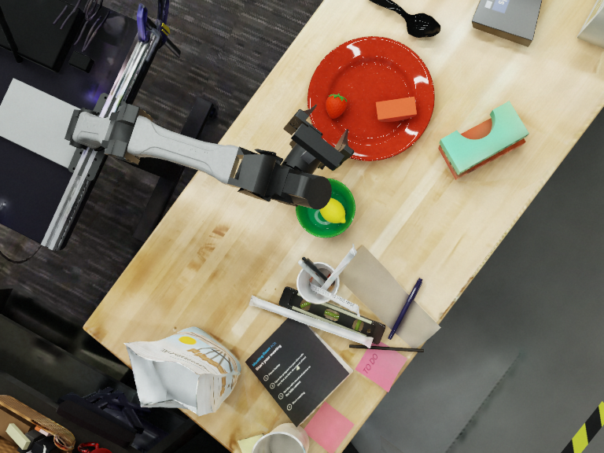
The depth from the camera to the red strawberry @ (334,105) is 1.28 m.
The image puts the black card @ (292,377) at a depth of 1.27 m.
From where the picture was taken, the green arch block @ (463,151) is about 1.21 m away.
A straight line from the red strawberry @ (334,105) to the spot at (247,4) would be 1.28 m long.
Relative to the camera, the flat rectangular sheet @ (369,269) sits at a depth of 1.29 m.
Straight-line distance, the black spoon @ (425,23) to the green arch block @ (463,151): 0.29 m.
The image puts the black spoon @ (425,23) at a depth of 1.31 m.
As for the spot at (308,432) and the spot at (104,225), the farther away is the spot at (104,225).
